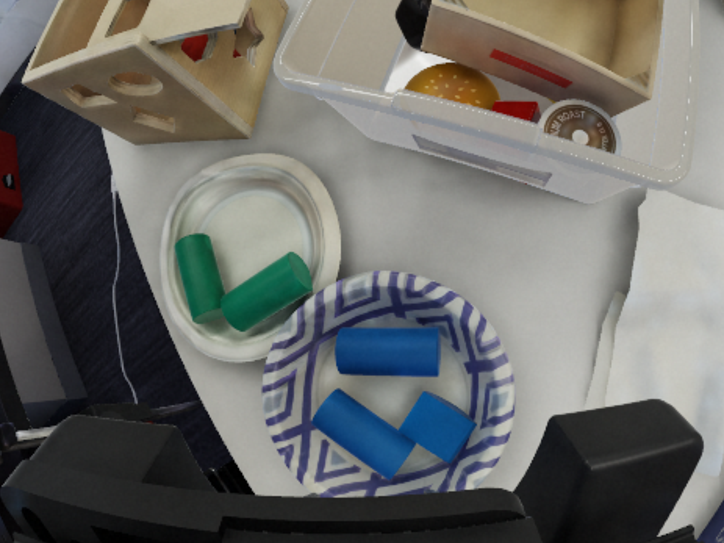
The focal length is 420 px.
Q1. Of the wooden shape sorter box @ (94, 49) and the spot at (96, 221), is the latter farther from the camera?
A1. Yep

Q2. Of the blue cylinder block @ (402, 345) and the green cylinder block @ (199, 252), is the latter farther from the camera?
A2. Yep

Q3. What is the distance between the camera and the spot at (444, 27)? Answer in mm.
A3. Roughly 200 millimetres.

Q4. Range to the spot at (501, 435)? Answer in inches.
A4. 8.2 inches, roughly.

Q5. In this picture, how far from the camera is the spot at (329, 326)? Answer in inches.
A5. 10.3 inches or so.

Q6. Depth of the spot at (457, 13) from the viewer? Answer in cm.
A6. 18.1 centimetres.

